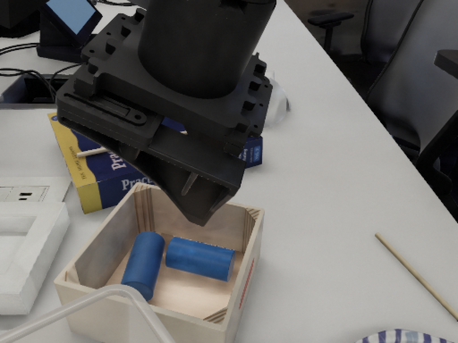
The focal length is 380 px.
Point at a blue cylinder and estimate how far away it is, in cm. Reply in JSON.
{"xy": [193, 263], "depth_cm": 34.3}
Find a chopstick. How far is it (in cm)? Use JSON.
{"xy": [380, 238], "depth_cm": 40.9}
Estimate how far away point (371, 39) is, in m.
1.81
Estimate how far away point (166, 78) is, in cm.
18.5
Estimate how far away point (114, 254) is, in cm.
35.1
